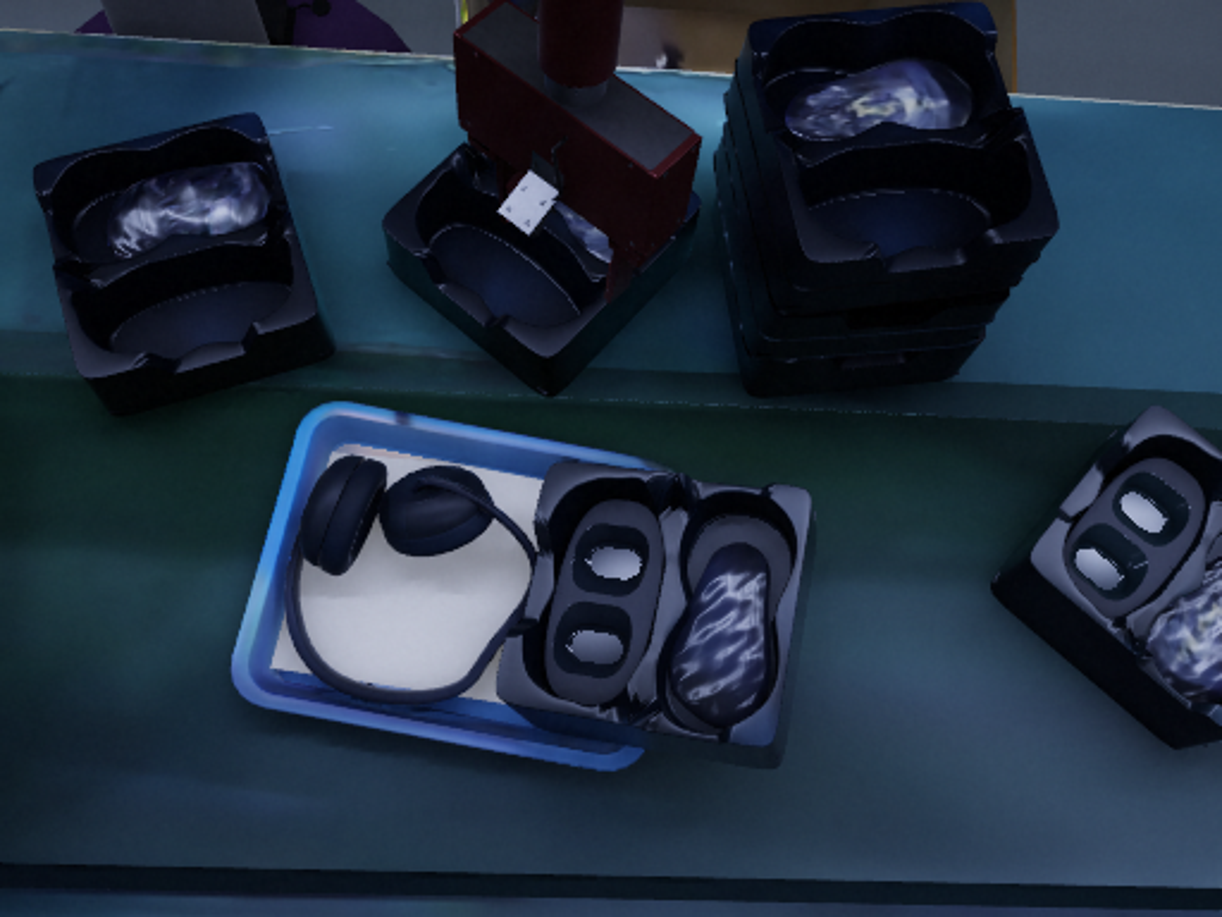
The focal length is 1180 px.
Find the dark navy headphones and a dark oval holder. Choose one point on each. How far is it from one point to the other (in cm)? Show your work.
Dark navy headphones: pixel (340, 524), depth: about 90.6 cm
Dark oval holder: pixel (597, 564), depth: about 93.7 cm
Difference across the image: about 20.0 cm
Depth difference = 93.7 - 90.6 = 3.1 cm
Distance = sqrt(difference across the image^2 + depth difference^2) = sqrt(20.0^2 + 3.1^2) = 20.2 cm
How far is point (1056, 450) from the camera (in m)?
1.060
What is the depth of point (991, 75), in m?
0.910
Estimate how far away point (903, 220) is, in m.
0.921
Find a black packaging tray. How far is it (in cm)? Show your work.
Location: (762, 743)
Edges: (635, 747), (681, 472)
Size in pixels = sqrt((681 - 635)^2 + (747 - 472)^2) = 279 px
Physical size: about 20.7 cm
Depth = focal length * physical size / size in pixels = 1180 * 20.7 / 279 = 87.5 cm
